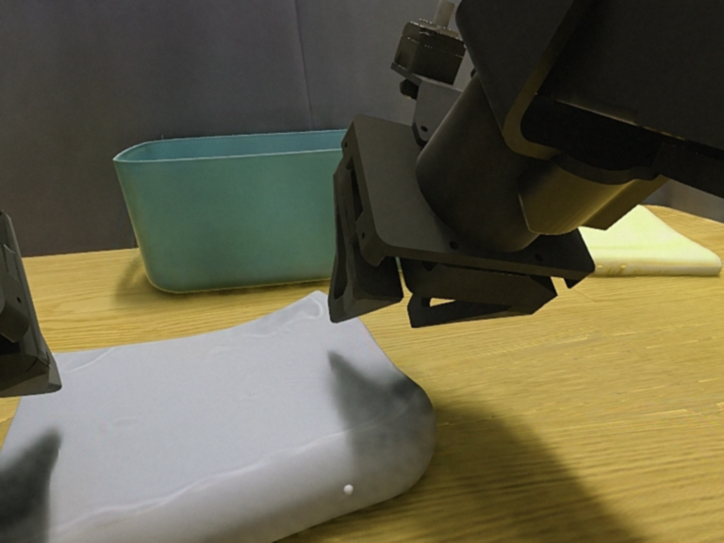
which is deeper the teal plastic bin near [241, 235] or the spot at [646, 395]
Answer in a sentence. Answer: The more distant is the teal plastic bin near [241, 235].
The spot at [76, 455] vs the spot at [447, 153], which is nearer the lens? Tell me briefly. Answer: Looks like the spot at [447, 153].
Depth reading at the spot at [559, 219]? Tell me briefly. Answer: Roughly 17.2 cm.
farther from camera: the spot at [441, 90] than the spot at [265, 185]? Answer: no
How much distance separates the camera from the spot at [699, 500]? Answer in a sentence. Answer: The camera is 22.3 cm from the spot at [699, 500].
